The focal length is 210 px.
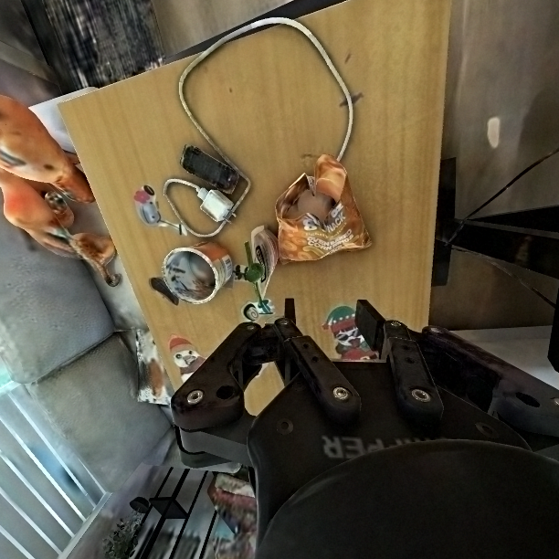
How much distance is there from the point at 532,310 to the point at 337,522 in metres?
1.870

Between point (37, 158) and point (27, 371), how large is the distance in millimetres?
849

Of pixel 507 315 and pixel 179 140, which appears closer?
pixel 179 140

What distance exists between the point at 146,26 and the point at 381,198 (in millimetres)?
1612

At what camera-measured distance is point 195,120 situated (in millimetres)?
278

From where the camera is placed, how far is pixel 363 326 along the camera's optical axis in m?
0.148

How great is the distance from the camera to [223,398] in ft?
0.244

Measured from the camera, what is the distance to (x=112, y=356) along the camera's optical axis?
118.7 cm

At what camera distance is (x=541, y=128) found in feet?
3.031

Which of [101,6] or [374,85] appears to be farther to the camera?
[101,6]

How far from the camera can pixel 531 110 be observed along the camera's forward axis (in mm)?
910

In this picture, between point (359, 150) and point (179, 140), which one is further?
point (179, 140)

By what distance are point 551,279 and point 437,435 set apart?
179.2 cm

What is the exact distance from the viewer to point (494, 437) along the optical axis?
0.061 metres

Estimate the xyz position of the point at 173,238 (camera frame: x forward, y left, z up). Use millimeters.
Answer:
(345, 172, 67)

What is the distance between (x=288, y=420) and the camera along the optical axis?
0.066m

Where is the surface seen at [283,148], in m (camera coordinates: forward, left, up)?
(0.271, -0.006, 0.171)
